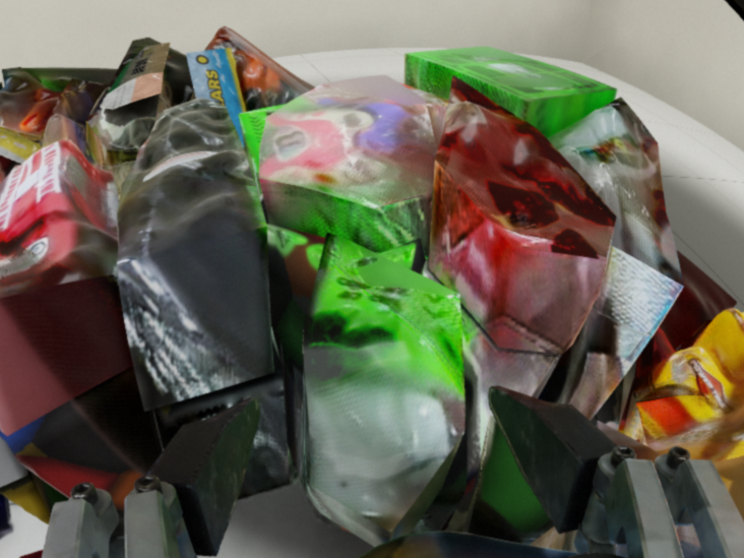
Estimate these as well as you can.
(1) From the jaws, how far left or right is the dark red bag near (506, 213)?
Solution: Right: 6.1cm.
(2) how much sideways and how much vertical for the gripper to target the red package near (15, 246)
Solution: Left: 18.9cm, up: 5.9cm.
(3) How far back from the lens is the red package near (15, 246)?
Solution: 16.7cm.
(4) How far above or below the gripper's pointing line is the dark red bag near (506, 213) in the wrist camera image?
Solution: Up: 6.4cm.
